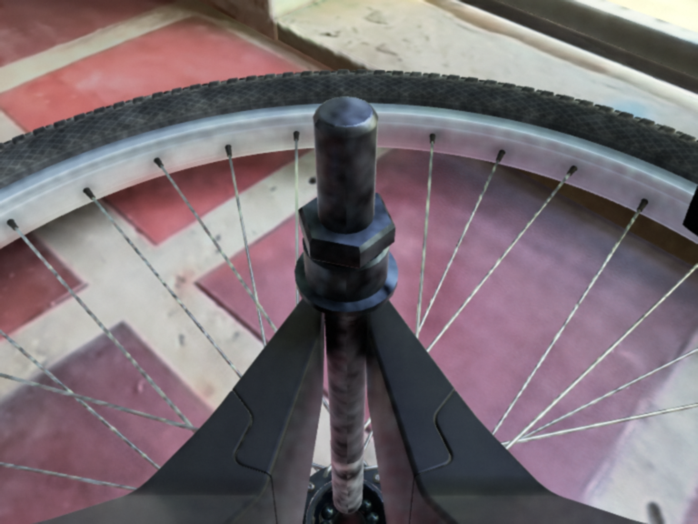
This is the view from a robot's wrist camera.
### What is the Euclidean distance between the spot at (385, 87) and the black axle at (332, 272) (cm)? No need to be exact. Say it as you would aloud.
Thirty-three centimetres.

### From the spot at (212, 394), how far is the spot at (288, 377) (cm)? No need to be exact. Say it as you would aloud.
Twenty-three centimetres.

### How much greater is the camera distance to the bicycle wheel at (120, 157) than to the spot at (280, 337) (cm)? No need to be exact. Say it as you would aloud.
Twenty-six centimetres.

